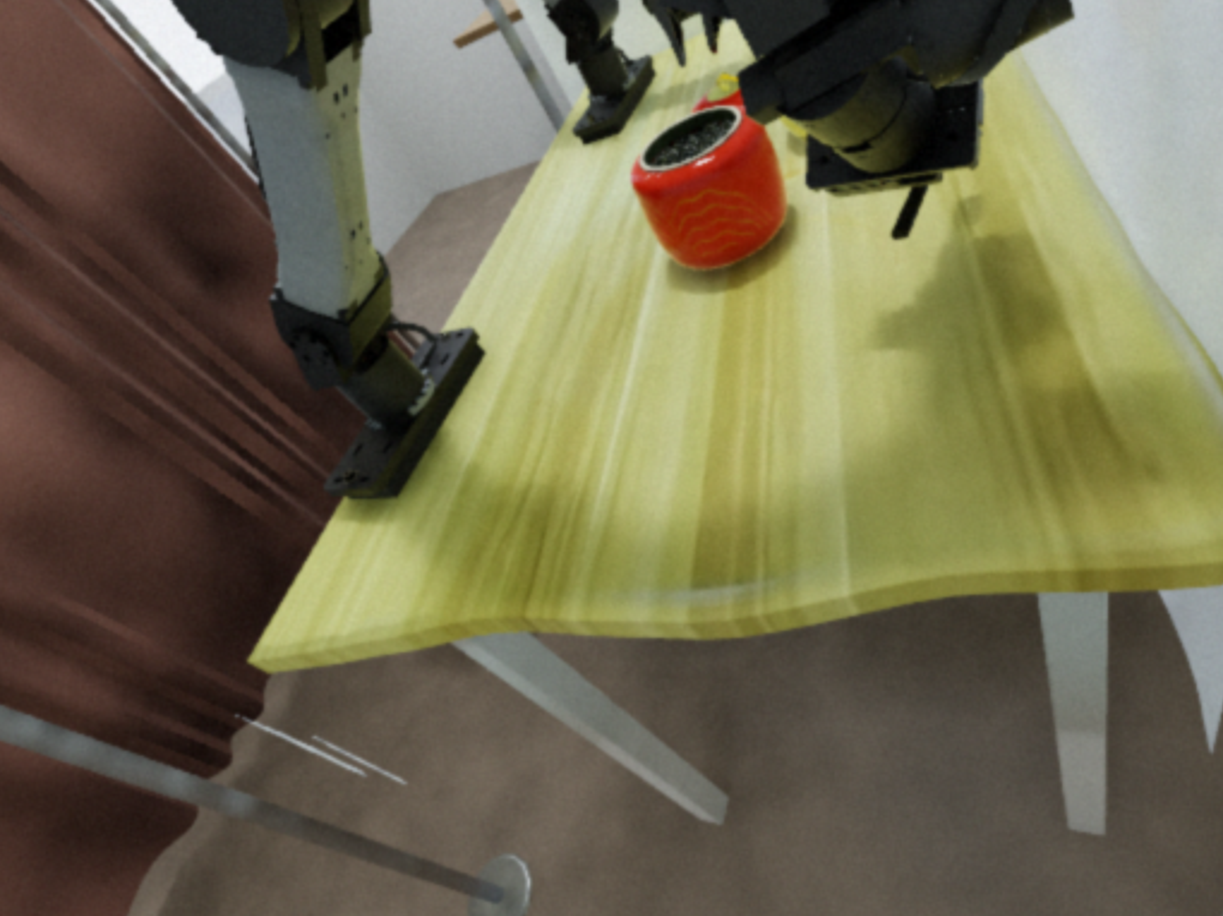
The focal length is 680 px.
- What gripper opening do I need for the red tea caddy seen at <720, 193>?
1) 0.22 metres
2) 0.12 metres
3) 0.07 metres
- 2
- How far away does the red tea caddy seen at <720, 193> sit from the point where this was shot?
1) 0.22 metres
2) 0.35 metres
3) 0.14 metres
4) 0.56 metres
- 4
